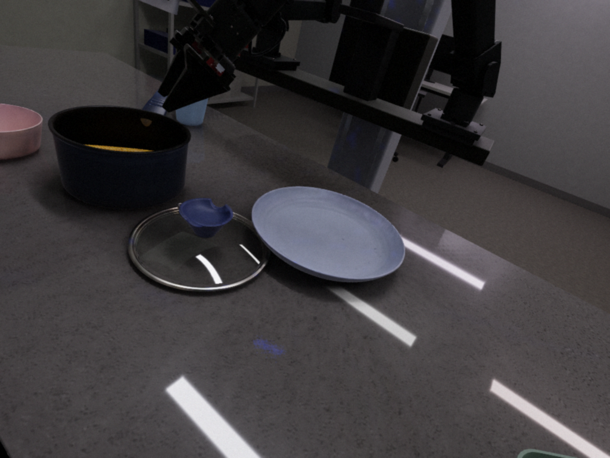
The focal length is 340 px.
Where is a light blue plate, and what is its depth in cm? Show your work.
Position in the image: (298, 213)
Edges: (252, 209), (403, 260)
Size in pixels = √((403 − 252)² + (260 − 209)²) = 159 px
Physical size ≈ 22.3 cm
Depth = focal length × physical size ÷ size in pixels = 340 × 22.3 ÷ 159 = 47.7 cm
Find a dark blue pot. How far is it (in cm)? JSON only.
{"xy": [124, 172], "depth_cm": 41.4}
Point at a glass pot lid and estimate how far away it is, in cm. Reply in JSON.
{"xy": [160, 239], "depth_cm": 39.2}
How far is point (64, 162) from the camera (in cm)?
41.4
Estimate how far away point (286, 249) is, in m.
0.44
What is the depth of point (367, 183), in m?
1.08
